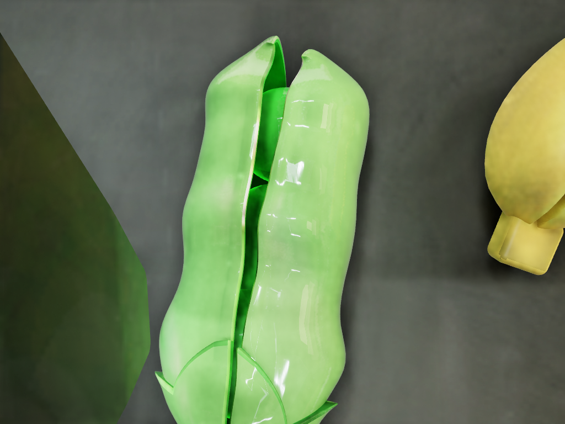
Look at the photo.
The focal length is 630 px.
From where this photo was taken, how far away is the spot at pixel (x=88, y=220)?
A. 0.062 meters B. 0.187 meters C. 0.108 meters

A.

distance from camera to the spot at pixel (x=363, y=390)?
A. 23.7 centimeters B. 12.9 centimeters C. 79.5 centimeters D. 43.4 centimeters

B.

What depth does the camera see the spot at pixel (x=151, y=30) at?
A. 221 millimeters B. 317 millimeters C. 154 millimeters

C.

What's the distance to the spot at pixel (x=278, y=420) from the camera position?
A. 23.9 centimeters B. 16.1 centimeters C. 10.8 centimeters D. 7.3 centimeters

C.

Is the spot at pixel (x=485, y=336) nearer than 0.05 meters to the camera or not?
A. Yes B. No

B.

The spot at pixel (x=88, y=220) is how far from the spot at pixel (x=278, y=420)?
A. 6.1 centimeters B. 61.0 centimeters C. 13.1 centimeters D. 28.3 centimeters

A.

